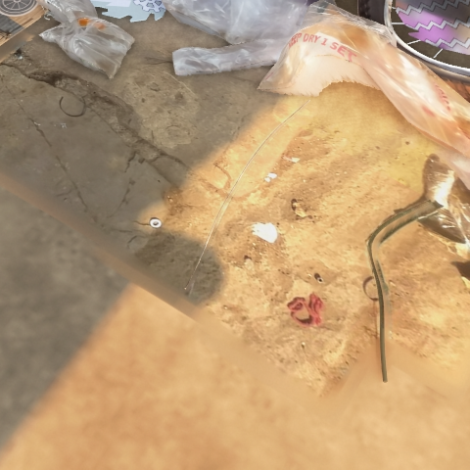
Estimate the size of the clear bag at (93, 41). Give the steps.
Physical size ≈ 14.3 cm
Edges: (60, 23), (123, 58)
Apparent size = √((123 - 60)² + (58 - 23)²) = 72 px
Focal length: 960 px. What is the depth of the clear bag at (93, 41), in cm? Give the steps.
Depth = focal length × physical size / apparent size = 960 × 14.3 / 72 = 190.7 cm
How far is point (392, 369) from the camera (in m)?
1.531
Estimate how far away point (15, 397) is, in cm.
142.2
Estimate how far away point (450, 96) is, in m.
1.826
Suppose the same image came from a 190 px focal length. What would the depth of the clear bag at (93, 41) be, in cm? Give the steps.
Depth = focal length × physical size / apparent size = 190 × 14.3 / 72 = 37.7 cm
